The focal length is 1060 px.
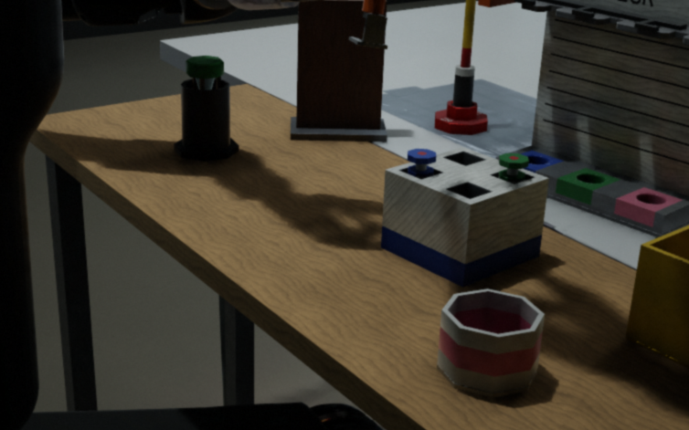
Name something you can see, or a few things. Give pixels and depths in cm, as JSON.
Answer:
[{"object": "dark cylinder", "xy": [202, 131], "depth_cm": 103.0}, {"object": "small octagonal container", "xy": [471, 332], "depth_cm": 64.9}, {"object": "block", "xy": [456, 233], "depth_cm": 79.2}, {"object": "rack", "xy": [626, 139], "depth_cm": 96.3}, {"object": "rod", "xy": [461, 81], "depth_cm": 113.1}]

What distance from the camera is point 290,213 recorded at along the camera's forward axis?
3.026 feet

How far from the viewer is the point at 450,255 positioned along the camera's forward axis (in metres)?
0.802

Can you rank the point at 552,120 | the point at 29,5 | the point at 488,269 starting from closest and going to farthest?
1. the point at 29,5
2. the point at 488,269
3. the point at 552,120

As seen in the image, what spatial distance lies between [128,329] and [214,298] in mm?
223

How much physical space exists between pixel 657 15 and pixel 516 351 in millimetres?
395

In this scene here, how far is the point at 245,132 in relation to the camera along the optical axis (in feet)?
3.671

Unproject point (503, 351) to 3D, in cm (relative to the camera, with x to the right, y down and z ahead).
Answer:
(9.6, 8.3, 64.8)

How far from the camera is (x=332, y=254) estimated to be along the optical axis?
33.37 inches

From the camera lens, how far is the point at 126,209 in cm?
94.5

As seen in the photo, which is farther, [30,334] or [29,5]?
[30,334]

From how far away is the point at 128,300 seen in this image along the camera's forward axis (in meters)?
2.341

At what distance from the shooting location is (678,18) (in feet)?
2.948

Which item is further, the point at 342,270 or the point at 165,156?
the point at 165,156

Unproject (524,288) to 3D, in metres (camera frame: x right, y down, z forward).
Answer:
(0.135, 0.055, 0.804)

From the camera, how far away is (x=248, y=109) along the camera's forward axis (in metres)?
1.196

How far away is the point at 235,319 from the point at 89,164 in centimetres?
39.2

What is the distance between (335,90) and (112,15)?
251mm
